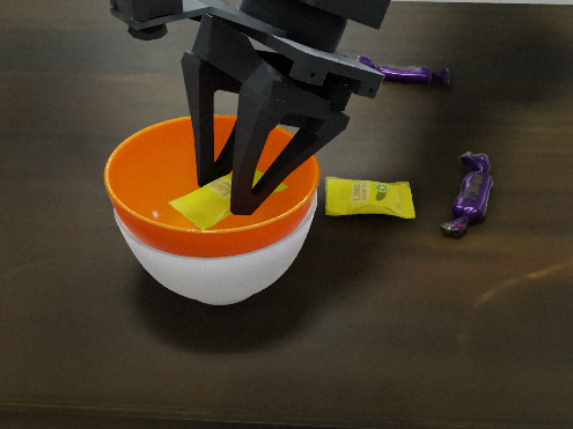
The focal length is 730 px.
<question>How far away does the yellow candy at (204,202) sit from the point where this was shot?
a) 416 mm b) 194 mm</question>
<answer>a) 416 mm</answer>
<question>The white bowl at (185,280) is how far from the camera?
a) 112 mm b) 386 mm c) 208 mm</question>
<answer>b) 386 mm</answer>
<question>Depth reading at the purple candy at (465,209)?
a) 939 mm b) 1786 mm c) 493 mm</question>
<answer>c) 493 mm</answer>
<question>Work out whether the surface at (285,52) or the surface at (479,194) is the more distant one.
a) the surface at (479,194) b) the surface at (285,52)</question>
<answer>a) the surface at (479,194)</answer>
<question>Distance, the purple candy at (465,209) to the yellow candy at (204,202)?
a) 122 mm b) 185 mm</question>
<answer>b) 185 mm</answer>
